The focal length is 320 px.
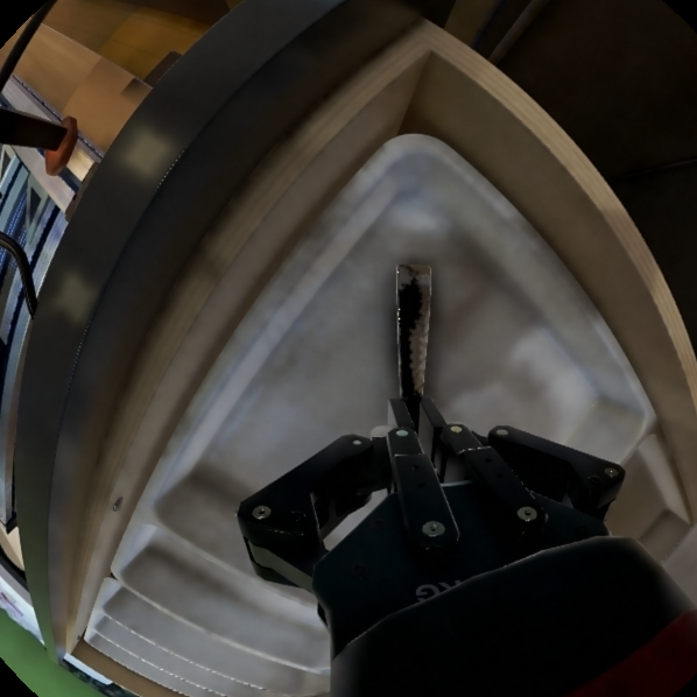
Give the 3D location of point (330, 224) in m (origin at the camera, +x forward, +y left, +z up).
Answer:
(0.113, 0.007, 0.046)

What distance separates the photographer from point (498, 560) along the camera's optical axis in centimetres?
5.9

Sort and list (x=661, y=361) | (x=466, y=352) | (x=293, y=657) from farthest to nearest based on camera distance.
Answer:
(x=293, y=657), (x=466, y=352), (x=661, y=361)

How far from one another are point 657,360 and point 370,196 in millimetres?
151

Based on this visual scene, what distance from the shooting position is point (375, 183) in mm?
111

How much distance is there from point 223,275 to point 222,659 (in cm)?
43.7

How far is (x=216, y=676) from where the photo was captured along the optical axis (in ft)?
0.872

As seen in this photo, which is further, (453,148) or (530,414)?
(530,414)

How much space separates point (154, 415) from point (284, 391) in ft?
0.279

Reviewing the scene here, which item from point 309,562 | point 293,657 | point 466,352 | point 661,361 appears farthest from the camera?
point 293,657

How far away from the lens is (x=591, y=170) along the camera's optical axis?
0.069m

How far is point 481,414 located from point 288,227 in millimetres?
153

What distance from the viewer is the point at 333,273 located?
0.156m

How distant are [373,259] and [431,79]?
0.095 m

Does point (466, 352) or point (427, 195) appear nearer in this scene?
point (427, 195)

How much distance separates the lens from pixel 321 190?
0.330 ft

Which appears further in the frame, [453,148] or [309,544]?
[453,148]

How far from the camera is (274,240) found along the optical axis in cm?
9.8

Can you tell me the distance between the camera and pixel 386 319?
0.553 feet

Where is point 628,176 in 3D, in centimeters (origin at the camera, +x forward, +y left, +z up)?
(28.9, -39.9, 24.9)

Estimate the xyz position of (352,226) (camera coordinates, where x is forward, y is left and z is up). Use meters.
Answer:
(0.127, -0.002, 0.050)

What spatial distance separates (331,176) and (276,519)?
0.347ft

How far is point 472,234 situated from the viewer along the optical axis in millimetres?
147
